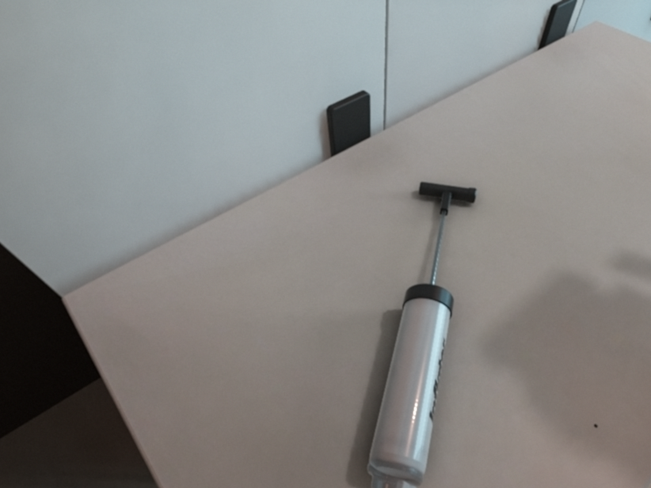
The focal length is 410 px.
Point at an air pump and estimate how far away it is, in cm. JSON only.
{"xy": [399, 462], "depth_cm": 23.7}
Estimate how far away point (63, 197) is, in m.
0.314
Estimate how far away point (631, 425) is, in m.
0.285
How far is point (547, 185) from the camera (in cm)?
42.3
